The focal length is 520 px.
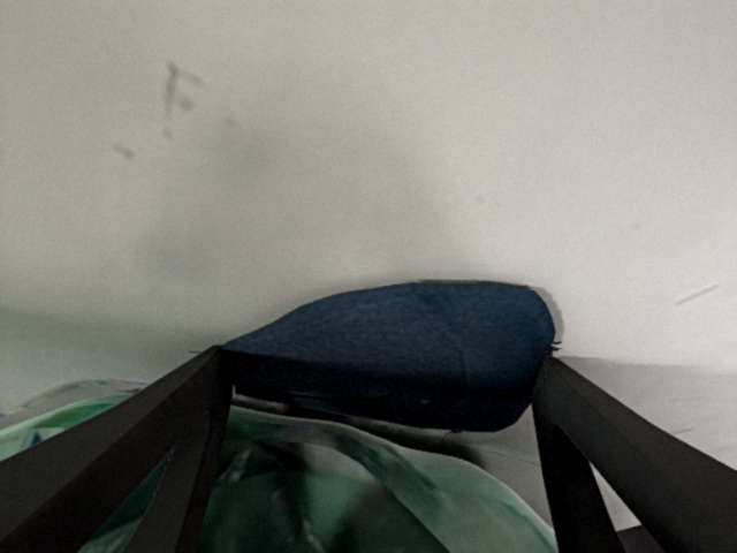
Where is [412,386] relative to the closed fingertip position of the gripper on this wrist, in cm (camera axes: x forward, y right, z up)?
(0.0, 0.7, -0.3)

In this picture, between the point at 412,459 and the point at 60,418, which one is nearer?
the point at 60,418

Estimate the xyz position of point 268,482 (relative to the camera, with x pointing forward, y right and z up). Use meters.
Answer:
(0.119, -0.023, -0.047)

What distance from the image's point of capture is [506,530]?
0.12m

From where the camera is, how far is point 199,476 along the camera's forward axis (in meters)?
0.10

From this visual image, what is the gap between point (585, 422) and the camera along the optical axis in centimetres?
8.8

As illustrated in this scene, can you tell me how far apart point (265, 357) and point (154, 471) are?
0.03 m

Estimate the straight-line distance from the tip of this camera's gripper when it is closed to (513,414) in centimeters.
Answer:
3.5

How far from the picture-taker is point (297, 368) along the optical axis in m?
0.11

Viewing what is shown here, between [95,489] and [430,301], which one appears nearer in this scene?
[95,489]

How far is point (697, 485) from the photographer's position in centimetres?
6.4

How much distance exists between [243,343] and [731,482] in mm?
85

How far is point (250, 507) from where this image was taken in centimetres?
11.5

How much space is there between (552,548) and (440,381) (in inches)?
1.81

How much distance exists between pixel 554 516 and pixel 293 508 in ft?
0.18

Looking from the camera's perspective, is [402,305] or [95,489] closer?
[95,489]

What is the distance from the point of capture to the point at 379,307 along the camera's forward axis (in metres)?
0.10

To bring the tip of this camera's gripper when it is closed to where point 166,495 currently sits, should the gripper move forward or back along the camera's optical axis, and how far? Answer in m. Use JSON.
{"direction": "back", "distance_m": 0.019}

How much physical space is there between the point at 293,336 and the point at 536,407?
56 mm

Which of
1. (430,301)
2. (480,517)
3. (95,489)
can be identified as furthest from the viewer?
(480,517)

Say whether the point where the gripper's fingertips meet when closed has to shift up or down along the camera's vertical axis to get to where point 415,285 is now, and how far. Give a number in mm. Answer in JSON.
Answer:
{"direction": "up", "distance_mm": 20}

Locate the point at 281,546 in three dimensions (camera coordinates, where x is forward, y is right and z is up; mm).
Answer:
(112, -19, -59)

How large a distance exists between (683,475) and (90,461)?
76mm

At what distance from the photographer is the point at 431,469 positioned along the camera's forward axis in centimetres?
12.9

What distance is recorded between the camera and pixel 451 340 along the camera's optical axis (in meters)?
0.10

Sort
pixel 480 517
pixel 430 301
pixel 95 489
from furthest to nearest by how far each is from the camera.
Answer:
1. pixel 480 517
2. pixel 430 301
3. pixel 95 489

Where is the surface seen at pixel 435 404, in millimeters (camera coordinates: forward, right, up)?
(122, 16, -30)
